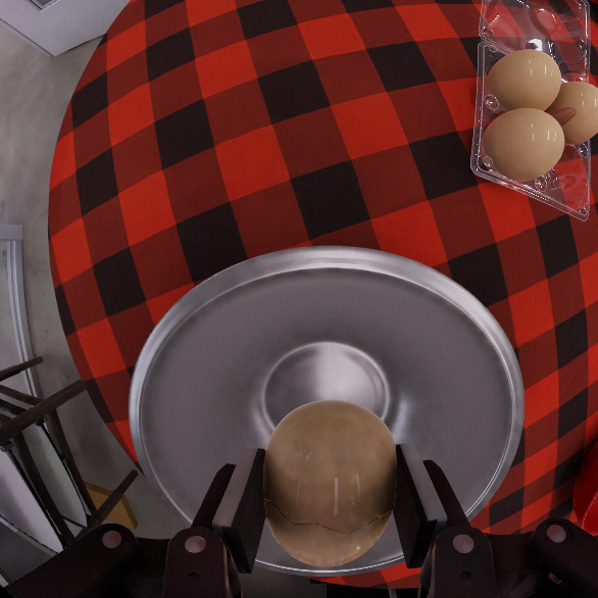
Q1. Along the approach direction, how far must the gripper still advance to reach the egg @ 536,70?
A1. 4.5 cm

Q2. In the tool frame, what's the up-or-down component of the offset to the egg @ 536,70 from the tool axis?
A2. Up 17.7 cm

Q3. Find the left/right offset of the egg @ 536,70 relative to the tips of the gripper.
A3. Right 11.9 cm

